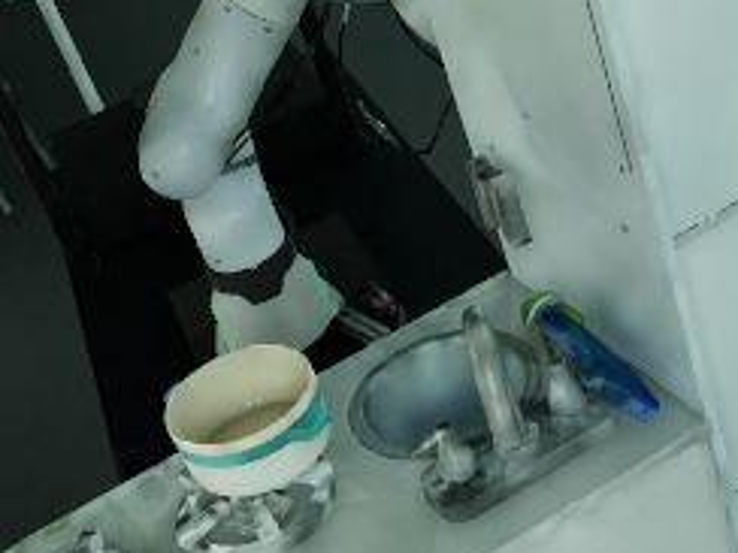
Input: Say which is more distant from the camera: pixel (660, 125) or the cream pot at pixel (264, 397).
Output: The cream pot at pixel (264, 397)
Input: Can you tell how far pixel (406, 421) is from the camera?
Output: Approx. 1.26 m
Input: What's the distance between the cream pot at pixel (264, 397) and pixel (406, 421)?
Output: Approx. 0.13 m
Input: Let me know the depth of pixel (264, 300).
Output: Approx. 1.89 m
